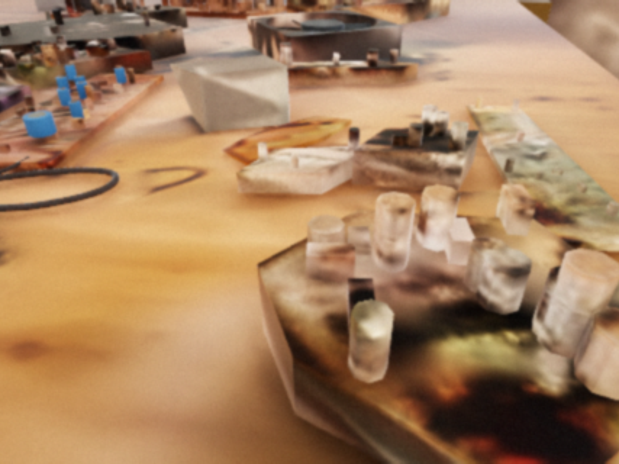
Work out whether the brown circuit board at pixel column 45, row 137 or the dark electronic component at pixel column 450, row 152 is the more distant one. brown circuit board
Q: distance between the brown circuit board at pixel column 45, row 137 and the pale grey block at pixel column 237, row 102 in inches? 4.1
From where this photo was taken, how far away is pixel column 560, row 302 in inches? 3.7
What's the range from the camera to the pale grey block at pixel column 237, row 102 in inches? 10.5
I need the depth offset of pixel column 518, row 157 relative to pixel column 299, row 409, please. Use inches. 4.6
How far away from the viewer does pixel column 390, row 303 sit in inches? 4.4
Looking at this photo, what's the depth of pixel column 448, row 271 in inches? 4.8
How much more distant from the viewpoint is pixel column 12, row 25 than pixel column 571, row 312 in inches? 13.5
